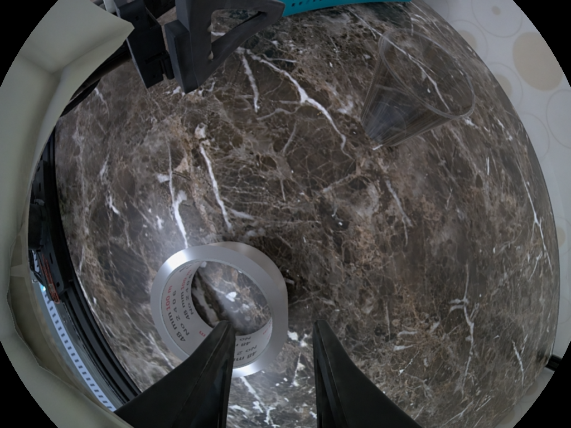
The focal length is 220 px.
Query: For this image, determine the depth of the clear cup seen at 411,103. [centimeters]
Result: Somewhere near 10.0 cm.
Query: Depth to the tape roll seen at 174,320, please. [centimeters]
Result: Estimated at 13.1 cm.
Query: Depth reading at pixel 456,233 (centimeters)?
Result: Around 17.2 cm.
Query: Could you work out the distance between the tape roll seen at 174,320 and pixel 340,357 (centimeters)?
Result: Straight line: 12.6 cm.
